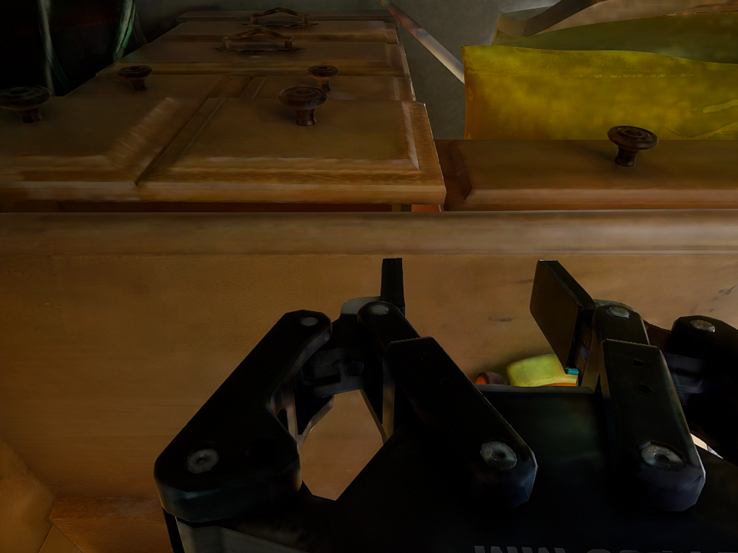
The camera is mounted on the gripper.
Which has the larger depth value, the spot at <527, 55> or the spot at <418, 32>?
the spot at <418, 32>

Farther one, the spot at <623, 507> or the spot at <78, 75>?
the spot at <78, 75>

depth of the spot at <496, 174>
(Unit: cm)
29.4 centimeters

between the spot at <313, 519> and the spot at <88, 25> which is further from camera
the spot at <88, 25>

